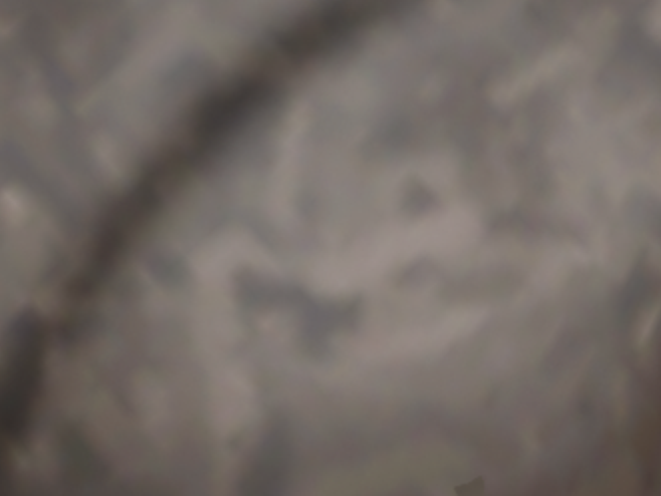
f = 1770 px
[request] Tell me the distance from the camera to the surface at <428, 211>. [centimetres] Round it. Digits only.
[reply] 17
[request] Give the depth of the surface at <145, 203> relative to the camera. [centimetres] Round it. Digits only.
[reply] 17
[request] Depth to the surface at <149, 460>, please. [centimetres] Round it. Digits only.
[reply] 17
